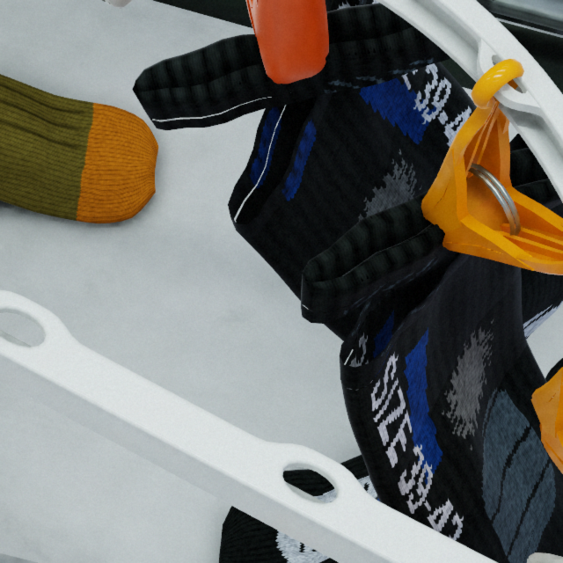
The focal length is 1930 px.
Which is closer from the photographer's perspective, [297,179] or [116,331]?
[297,179]

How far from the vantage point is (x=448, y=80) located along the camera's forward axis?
1.878 ft

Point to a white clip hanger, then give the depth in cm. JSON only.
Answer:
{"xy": [29, 371], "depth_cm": 35.8}

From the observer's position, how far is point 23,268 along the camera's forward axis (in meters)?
0.83

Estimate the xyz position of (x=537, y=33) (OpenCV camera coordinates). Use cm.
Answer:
(11.7, -11.4, 88.4)

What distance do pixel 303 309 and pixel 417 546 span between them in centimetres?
13.0

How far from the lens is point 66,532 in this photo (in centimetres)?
78.5

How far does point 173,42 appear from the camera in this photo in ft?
2.88

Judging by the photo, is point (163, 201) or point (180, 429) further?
point (163, 201)

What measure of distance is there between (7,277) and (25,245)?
0.055 ft

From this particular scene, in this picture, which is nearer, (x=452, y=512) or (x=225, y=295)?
(x=452, y=512)

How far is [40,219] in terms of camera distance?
0.84m

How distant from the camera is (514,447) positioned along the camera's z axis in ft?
1.95

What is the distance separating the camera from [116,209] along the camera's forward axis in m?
0.84

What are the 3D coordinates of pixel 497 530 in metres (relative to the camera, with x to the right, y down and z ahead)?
(0.065, 0.075, 0.580)

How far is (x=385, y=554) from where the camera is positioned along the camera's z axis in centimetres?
34.9

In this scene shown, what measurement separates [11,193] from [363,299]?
390 millimetres

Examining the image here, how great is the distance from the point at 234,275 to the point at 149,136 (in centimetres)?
7.6

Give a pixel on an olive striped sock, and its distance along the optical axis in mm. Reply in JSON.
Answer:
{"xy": [115, 171], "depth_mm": 844}
